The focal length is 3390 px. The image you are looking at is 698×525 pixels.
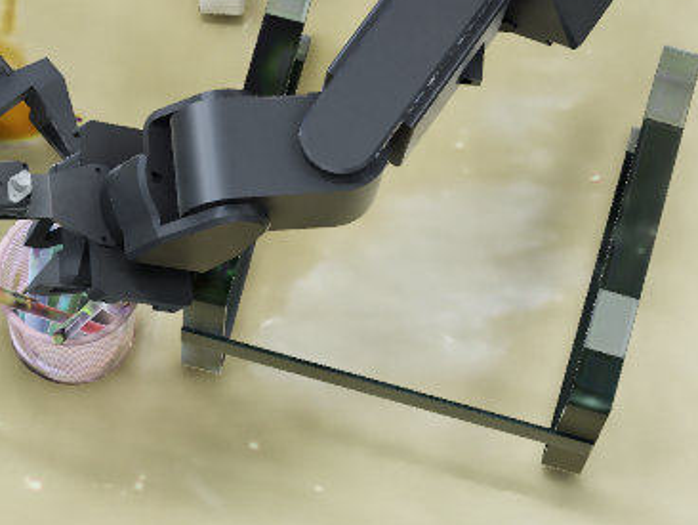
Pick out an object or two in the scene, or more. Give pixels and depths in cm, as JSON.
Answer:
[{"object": "black laptop stand", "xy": [601, 335], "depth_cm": 197.7}]

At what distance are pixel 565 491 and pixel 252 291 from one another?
0.232 m

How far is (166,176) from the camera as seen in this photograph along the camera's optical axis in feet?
6.022

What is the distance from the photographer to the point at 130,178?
6.008ft

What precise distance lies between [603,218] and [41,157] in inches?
14.07

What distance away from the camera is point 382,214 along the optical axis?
214.0cm

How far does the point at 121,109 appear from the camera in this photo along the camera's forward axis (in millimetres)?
2153

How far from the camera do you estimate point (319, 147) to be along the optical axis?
5.875ft

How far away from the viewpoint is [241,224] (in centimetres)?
180.1

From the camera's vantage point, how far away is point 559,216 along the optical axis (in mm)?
2146

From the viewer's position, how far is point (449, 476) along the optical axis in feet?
6.846

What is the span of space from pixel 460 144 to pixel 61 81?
26.9 centimetres

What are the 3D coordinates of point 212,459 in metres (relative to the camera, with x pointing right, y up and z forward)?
(-0.084, -0.121, 2.082)

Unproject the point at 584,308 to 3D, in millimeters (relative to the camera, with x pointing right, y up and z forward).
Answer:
(148, -29, 2122)
